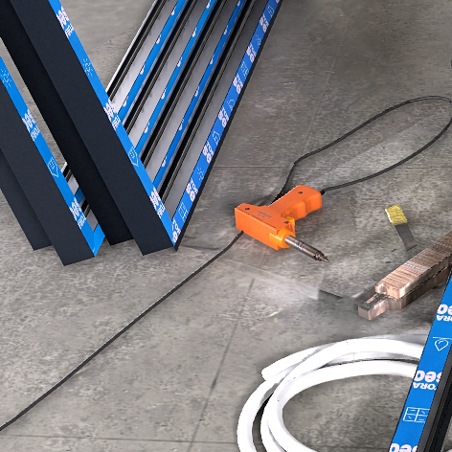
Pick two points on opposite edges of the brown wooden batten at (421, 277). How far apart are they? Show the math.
True size ~ 4.8 cm
Endpoints: (409, 259), (429, 289)
Apparent size = sqrt((429 - 409)**2 + (289 - 259)**2) = 36 px
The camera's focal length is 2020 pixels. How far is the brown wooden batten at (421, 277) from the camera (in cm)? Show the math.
Distance from the camera = focal length * true size / apparent size = 2020 * 4.8 / 36 = 269.3 cm
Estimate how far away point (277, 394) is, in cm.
236.5
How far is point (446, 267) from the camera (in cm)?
261.0
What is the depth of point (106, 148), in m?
2.66
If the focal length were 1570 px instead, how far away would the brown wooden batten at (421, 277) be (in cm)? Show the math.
Distance from the camera = focal length * true size / apparent size = 1570 * 4.8 / 36 = 209.3 cm
